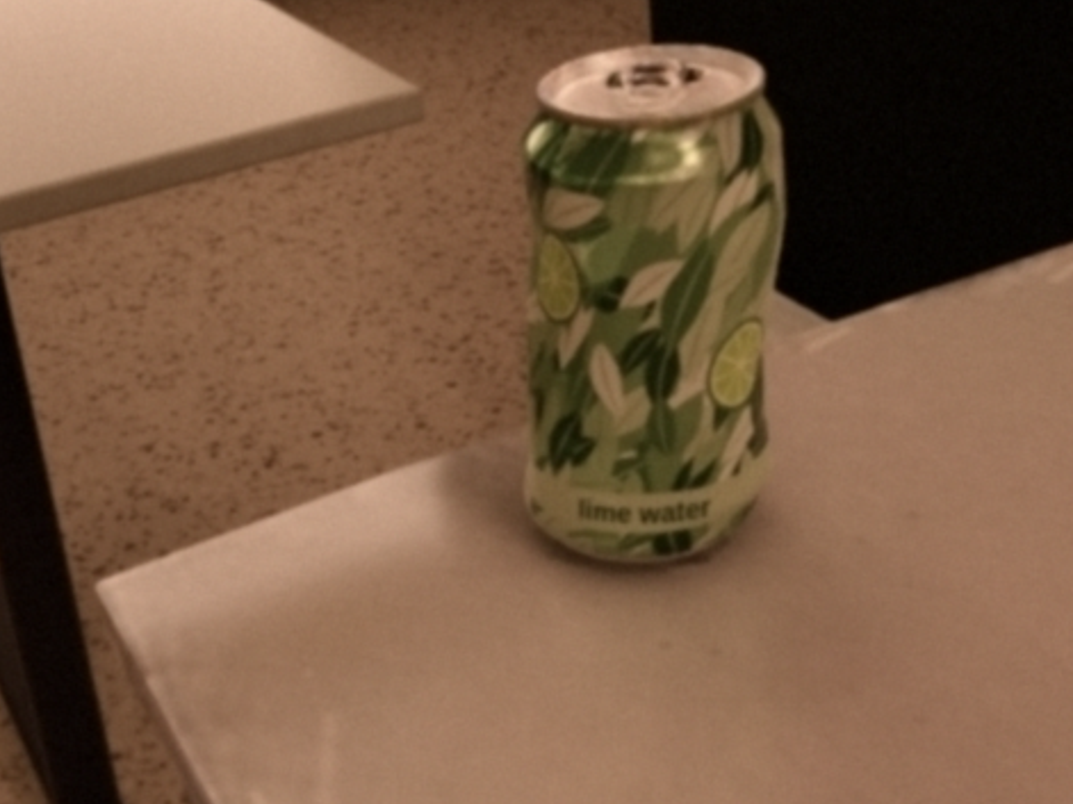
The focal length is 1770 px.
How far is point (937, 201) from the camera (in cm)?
127.7
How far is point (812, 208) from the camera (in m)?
1.423
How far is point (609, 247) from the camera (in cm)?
41.0
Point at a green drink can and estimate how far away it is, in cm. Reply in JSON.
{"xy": [666, 171], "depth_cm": 39.7}
